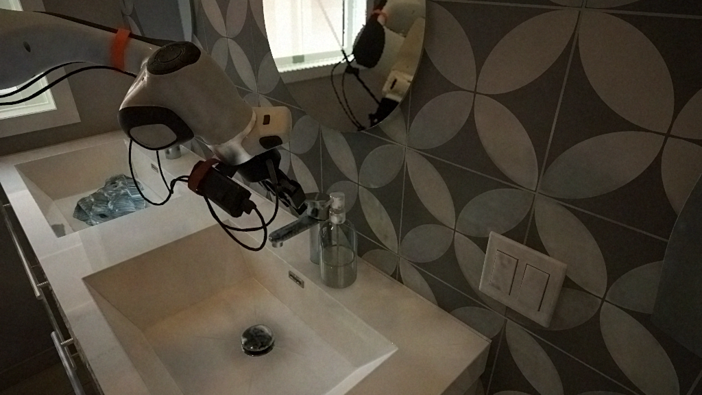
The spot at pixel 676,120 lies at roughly 42.0 cm from the camera.
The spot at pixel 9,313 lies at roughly 154.5 cm from the camera.
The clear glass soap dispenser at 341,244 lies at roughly 76.4 cm from the camera.
